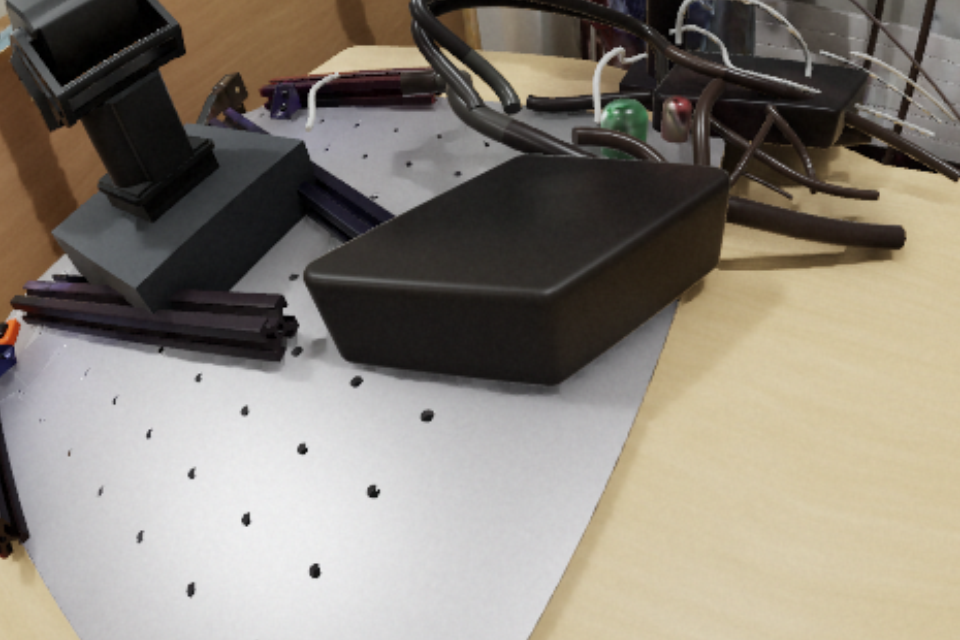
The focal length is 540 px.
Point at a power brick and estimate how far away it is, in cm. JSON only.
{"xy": [475, 281], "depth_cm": 20.0}
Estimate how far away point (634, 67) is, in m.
0.443
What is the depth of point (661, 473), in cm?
20.0
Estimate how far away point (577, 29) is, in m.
1.671
